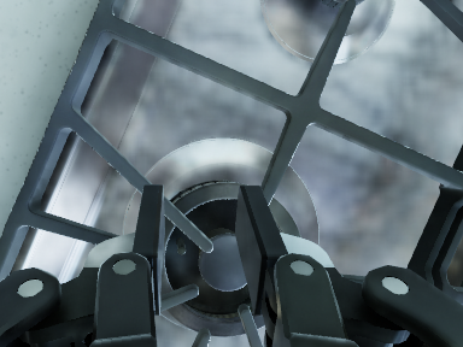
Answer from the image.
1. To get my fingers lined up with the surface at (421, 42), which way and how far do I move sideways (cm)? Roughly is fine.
20 right
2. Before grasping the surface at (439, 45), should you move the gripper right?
Yes.
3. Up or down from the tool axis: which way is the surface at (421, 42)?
up
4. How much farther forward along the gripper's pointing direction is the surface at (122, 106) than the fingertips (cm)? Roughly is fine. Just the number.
16
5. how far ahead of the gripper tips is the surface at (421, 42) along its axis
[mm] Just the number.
217
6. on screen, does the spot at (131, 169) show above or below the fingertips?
Above.
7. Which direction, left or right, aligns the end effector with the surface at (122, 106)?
left
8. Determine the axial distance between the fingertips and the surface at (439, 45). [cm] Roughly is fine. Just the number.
22
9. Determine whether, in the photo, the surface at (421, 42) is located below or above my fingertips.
Above.
